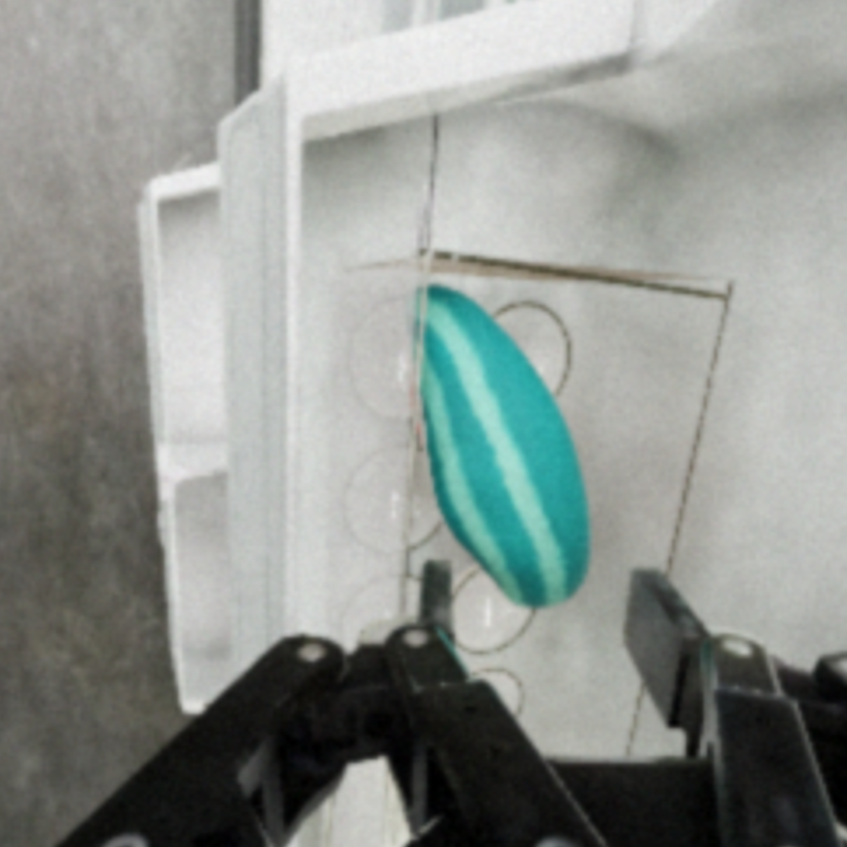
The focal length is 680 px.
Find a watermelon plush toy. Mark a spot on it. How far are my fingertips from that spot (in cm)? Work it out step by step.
Where the fingertips would meet: at (537, 598), depth ≈ 17.4 cm
Watermelon plush toy: at (505, 505), depth ≈ 20.9 cm
Forward = object depth - fingertip depth = 20.9 - 17.4 = 3.5 cm
Right of the fingertips ≈ -0.4 cm
Down from the fingertips ≈ -2.4 cm
Distance = sqrt(forward^2 + right^2 + down^2) = sqrt(3.5^2 + (-0.4)^2 + (-2.4)^2) = 4.3 cm
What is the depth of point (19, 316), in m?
1.22
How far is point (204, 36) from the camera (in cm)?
118.4
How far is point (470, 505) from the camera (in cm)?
20.7
